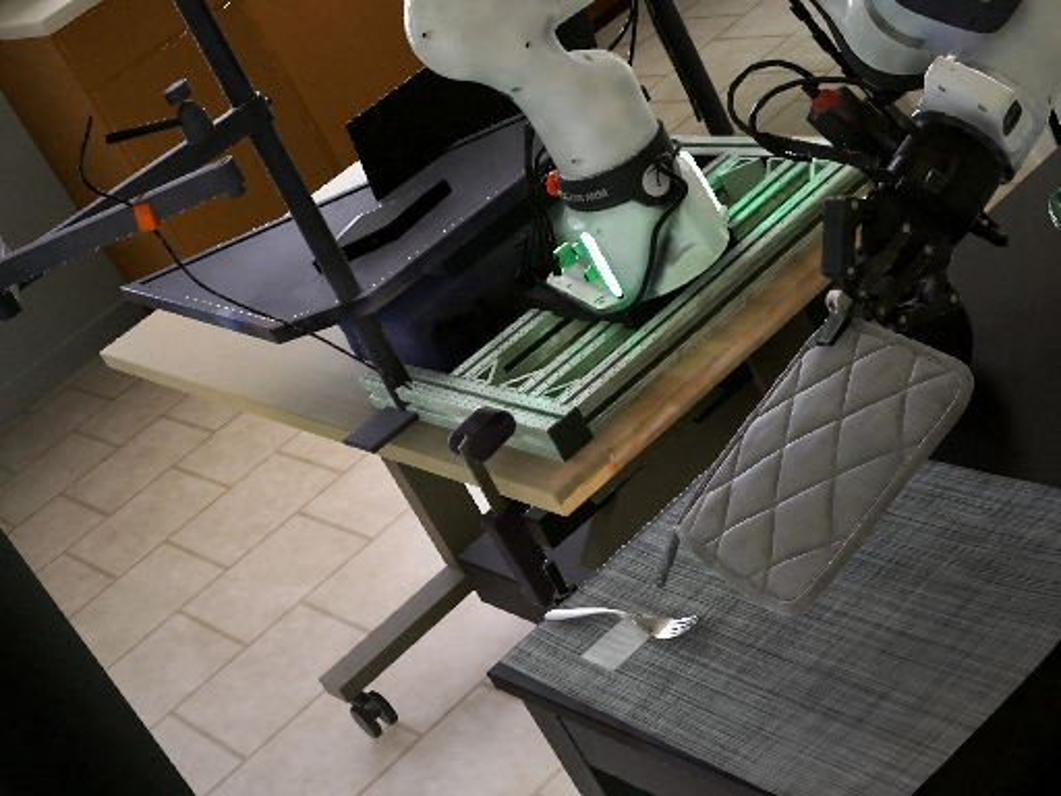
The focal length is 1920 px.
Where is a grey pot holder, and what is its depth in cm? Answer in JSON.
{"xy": [836, 396], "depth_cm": 133.1}
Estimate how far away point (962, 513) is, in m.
1.450
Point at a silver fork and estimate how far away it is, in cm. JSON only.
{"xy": [660, 631], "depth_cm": 150.0}
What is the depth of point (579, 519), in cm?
185.6
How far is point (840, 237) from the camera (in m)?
1.372
